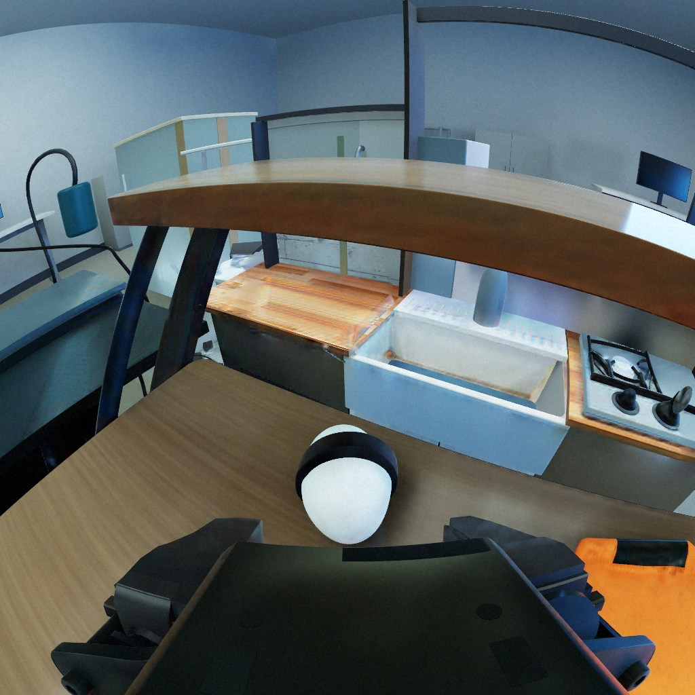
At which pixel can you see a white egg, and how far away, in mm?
(338, 467), 115 mm

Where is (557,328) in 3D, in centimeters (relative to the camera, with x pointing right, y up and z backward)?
(39.3, 3.6, -56.0)

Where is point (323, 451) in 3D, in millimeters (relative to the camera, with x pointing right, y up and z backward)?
(-9, -37, -117)

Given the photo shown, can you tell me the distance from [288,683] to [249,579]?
0.01 m

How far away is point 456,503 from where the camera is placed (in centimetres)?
13.8

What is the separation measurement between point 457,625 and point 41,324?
25.65 inches

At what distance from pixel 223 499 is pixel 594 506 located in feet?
0.58

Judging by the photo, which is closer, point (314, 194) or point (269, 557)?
point (269, 557)

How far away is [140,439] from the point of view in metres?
0.17

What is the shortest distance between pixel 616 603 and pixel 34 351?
0.70 meters

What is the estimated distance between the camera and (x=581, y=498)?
5.10 inches

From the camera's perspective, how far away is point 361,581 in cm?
2.3

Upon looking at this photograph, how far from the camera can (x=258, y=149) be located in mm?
648

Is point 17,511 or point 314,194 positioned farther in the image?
point 17,511

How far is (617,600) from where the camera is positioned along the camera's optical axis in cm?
8.1

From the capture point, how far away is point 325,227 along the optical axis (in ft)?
0.27

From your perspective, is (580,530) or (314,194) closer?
(314,194)

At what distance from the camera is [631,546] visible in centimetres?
9.5
